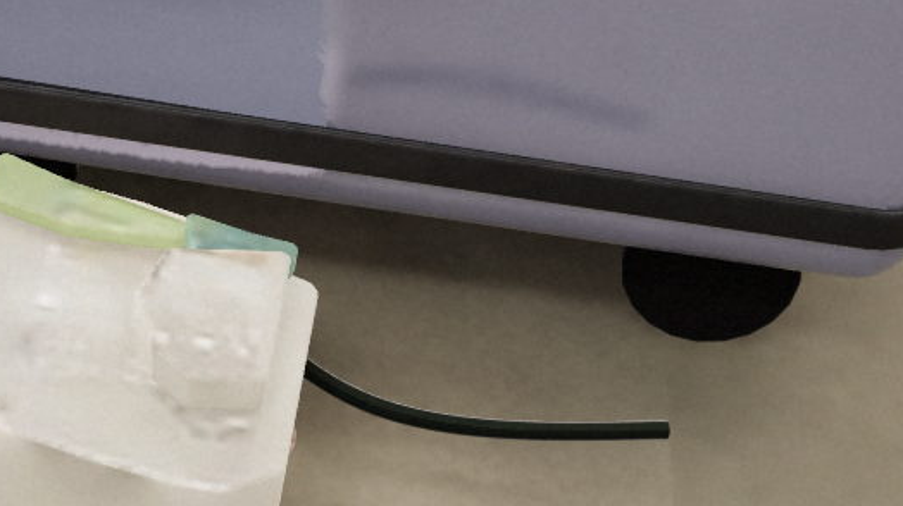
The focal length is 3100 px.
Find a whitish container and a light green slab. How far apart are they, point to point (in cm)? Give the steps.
Whitish container: pixel (186, 308), depth ~ 173.3 cm
Light green slab: pixel (16, 191), depth ~ 181.4 cm
Offset in the image plane ~ 12.3 cm
Depth offset = 181.4 - 173.3 = 8.1 cm
Distance = sqrt(offset in the image plane**2 + depth offset**2) = sqrt(12.3**2 + 8.1**2) = 14.7 cm
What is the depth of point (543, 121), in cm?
189.3
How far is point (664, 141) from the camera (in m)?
1.90
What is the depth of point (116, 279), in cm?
178.4
